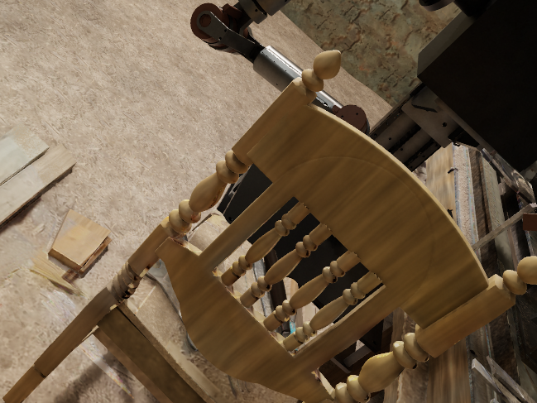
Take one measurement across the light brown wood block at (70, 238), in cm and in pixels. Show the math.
Real size ~ 10.1 cm
Edges: (57, 231), (94, 251)
Size in the image = sqrt((94 - 57)**2 + (251 - 231)**2) = 42 px
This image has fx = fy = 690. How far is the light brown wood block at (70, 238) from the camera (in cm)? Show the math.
Distance from the camera = focal length * real size / size in the image = 690 * 10.1 / 42 = 165.9 cm
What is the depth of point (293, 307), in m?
0.989
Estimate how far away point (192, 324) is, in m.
1.060
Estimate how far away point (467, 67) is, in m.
1.295
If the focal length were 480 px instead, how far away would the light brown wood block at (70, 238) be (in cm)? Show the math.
Distance from the camera = focal length * real size / size in the image = 480 * 10.1 / 42 = 115.4 cm
